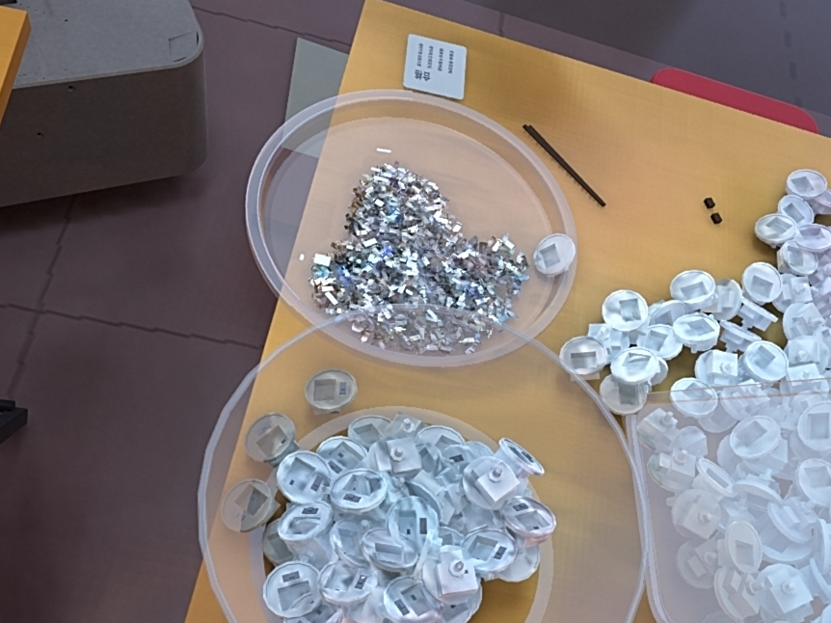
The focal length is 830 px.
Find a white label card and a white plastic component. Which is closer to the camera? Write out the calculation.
White label card: at (432, 73), depth ~ 67.6 cm
White plastic component: at (482, 478), depth ~ 46.6 cm
Depths: 46.6 < 67.6
Answer: white plastic component
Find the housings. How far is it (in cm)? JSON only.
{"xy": [413, 530], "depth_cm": 46.6}
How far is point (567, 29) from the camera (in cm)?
154.3
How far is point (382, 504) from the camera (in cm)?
46.6
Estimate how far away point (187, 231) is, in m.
1.178
